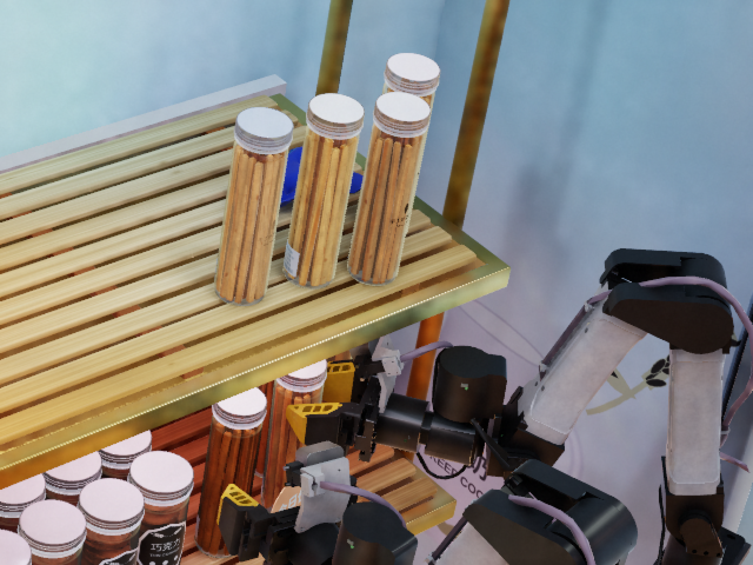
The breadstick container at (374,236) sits 2.3 m from the camera.
